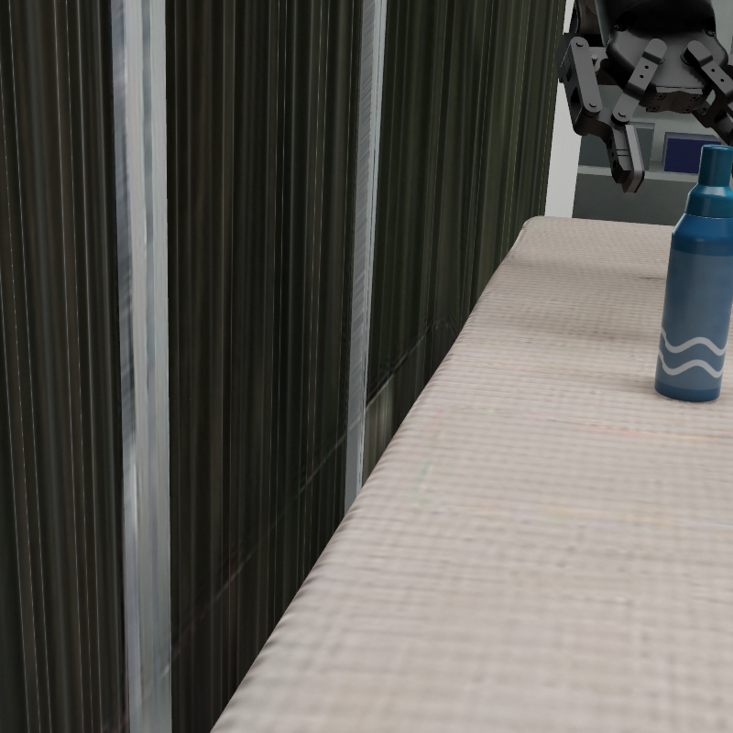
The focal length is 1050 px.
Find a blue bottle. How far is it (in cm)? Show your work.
Position in the image: (692, 246)
Endpoints: (686, 401), (709, 217)
Span in pixels = √((709 - 686)² + (401 - 217)²) = 185 px
True span ≈ 10.9 cm
Distance = focal length · true span / span in pixels = 1050 · 10.9 / 185 = 61.9 cm
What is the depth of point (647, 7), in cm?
67.2
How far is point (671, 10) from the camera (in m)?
0.676
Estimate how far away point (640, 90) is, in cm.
65.5
